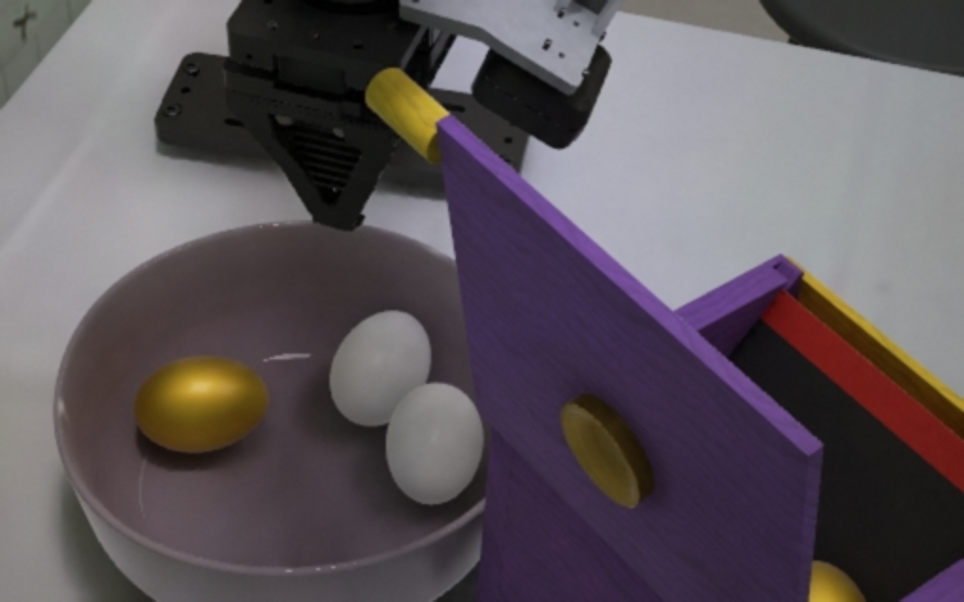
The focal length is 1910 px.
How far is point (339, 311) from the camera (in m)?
0.928
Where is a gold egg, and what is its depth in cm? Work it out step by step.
Pixel: (189, 394)
Opposite edges: (134, 404), (266, 404)
Size in pixels = 266 - 134 = 132 px
True size: about 6.0 cm
Depth = focal length * true size / size in pixels = 1910 * 6.0 / 132 = 86.8 cm
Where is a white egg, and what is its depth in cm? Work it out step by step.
Pixel: (401, 362)
Opposite edges: (339, 409), (420, 323)
Size in pixels = sqrt((420 - 339)^2 + (409 - 323)^2) = 118 px
True size: about 5.6 cm
Depth = focal length * true size / size in pixels = 1910 * 5.6 / 118 = 90.6 cm
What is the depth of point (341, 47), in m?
0.661
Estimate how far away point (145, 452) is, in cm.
88.2
